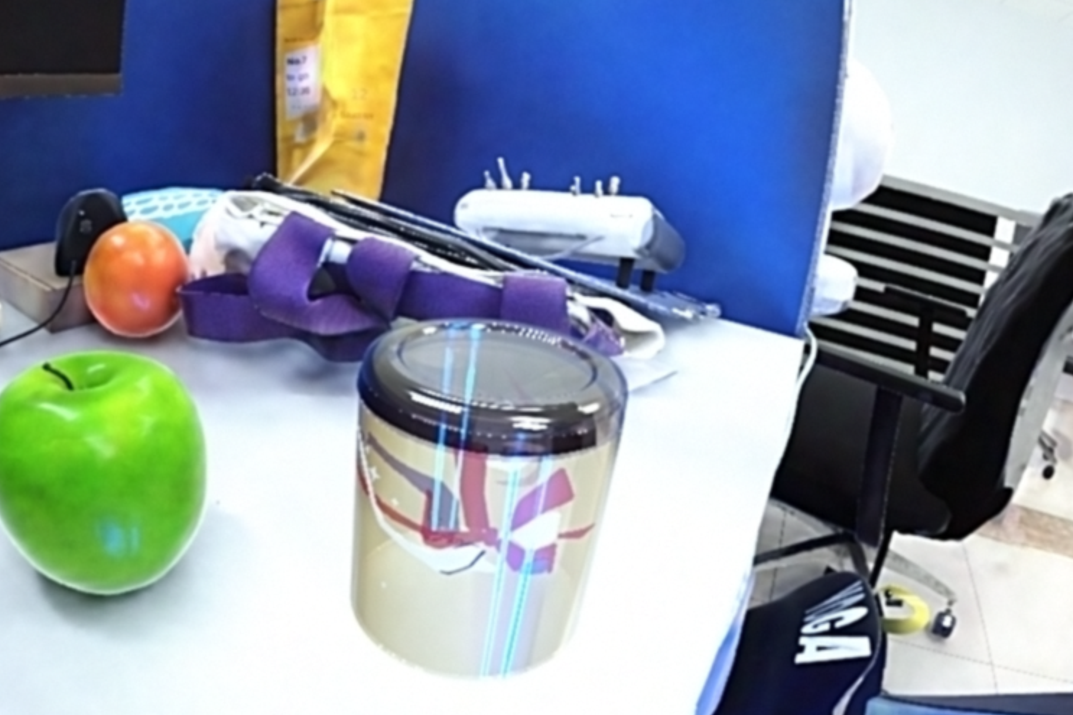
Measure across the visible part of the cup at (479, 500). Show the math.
Actual span ≈ 7.0 cm
Edges: (354, 482), (604, 518)
Apparent span = √((604 − 354)² + (518 − 482)²) = 253 px
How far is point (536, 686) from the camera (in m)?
0.168
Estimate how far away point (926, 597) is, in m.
1.167
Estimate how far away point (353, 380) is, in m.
0.371
